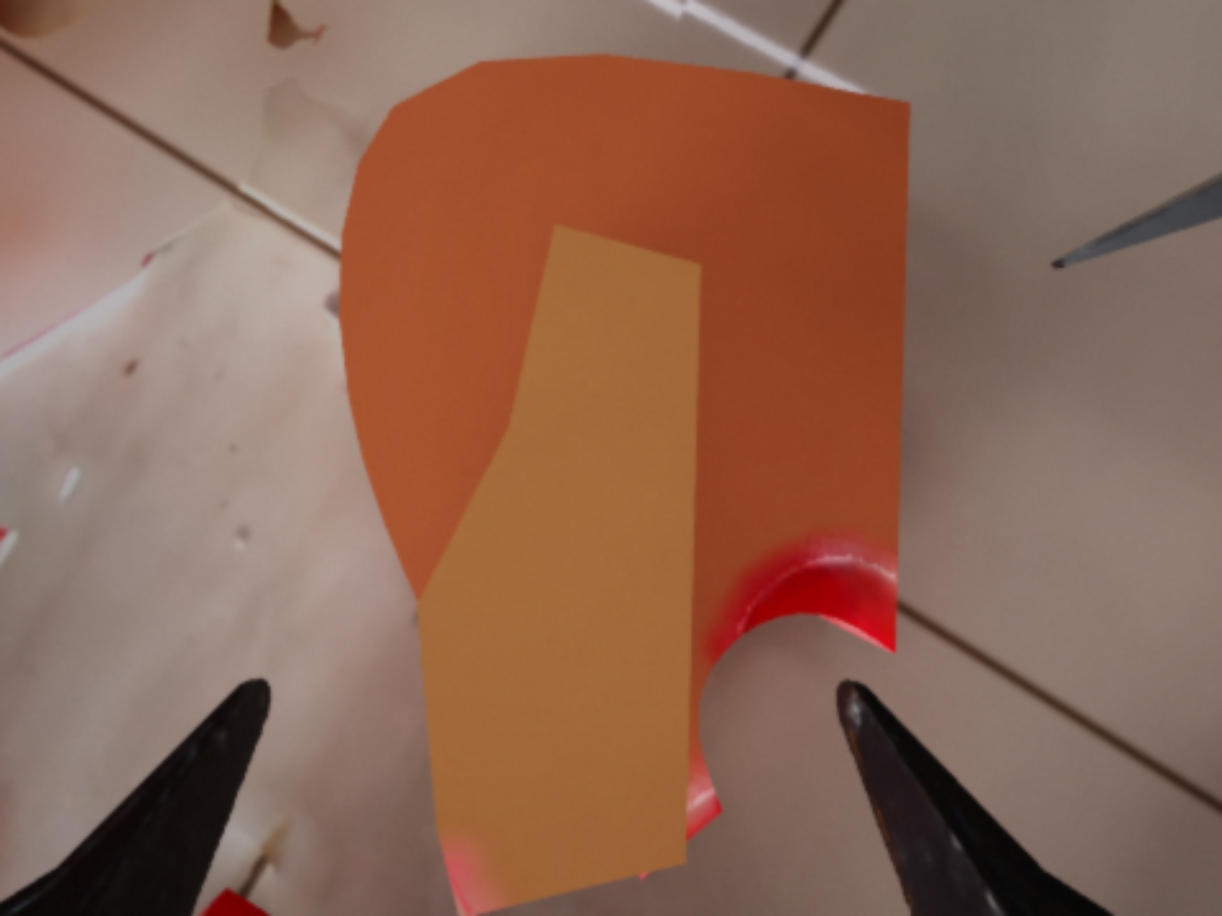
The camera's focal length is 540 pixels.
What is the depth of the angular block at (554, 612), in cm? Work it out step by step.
True size ≈ 15.0 cm
Endpoints: (547, 897), (564, 227)
Size in the image = √((564 − 547)² + (897 − 227)²) = 670 px
Depth = focal length × true size / size in the image = 540 × 15.0 / 670 = 12.1 cm
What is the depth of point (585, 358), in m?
0.125
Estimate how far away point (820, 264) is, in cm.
17.5
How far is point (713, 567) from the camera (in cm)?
16.9
